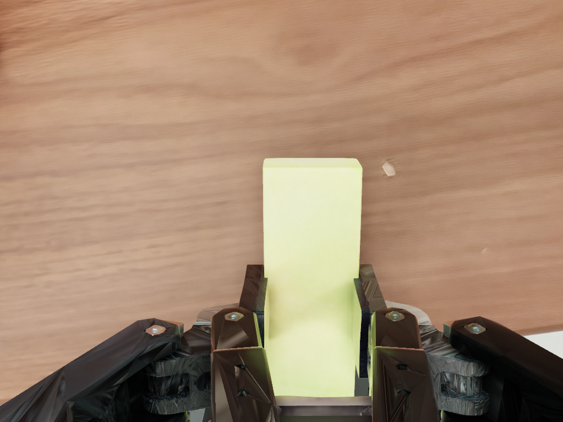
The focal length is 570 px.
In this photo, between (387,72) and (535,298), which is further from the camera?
(535,298)

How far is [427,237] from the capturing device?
0.210 meters

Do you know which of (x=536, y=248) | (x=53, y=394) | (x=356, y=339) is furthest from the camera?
(x=536, y=248)

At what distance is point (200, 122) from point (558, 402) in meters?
0.139

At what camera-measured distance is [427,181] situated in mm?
203

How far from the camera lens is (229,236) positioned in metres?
0.211

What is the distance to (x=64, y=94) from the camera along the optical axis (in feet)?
0.647

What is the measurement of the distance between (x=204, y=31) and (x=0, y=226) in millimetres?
105

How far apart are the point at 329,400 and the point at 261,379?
0.016 meters

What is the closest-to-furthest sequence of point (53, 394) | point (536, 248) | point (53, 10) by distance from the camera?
point (53, 394) < point (53, 10) < point (536, 248)

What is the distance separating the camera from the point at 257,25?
189 mm

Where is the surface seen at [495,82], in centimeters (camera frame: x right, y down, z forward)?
(7.3, -4.4, 19.3)

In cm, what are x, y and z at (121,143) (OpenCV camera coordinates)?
(-5.7, -2.4, 20.2)

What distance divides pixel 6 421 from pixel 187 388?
4.7 cm

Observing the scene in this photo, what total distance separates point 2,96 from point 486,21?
0.546ft

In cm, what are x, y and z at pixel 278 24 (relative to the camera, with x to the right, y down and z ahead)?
(-0.1, -6.2, 18.9)

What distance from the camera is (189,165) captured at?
0.203 metres

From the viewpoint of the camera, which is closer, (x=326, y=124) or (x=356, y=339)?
(x=356, y=339)

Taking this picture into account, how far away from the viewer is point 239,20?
0.620 feet

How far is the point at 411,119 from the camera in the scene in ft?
0.647

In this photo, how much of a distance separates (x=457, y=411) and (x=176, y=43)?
14.2 cm

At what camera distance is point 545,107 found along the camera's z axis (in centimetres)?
19.5
